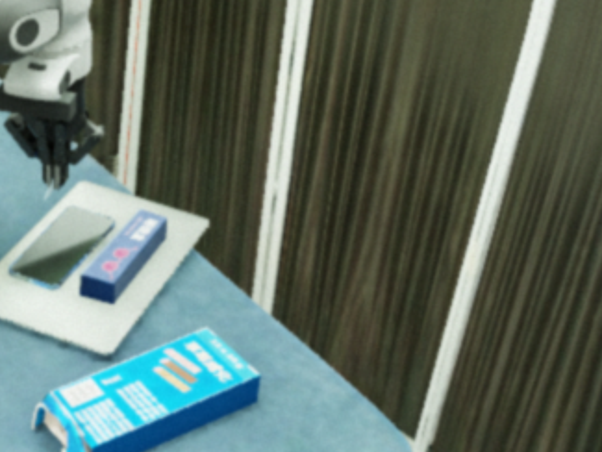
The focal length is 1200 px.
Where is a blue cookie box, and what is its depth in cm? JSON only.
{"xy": [102, 430], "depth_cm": 130.2}
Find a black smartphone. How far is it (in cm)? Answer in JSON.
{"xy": [49, 265], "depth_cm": 155.7}
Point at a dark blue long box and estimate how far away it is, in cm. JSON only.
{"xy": [141, 230], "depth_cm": 159.7}
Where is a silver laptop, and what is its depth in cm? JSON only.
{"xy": [84, 321], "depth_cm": 148.6}
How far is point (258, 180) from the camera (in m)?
2.306
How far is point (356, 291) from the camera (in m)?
2.106
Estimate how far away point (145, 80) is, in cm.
265.6
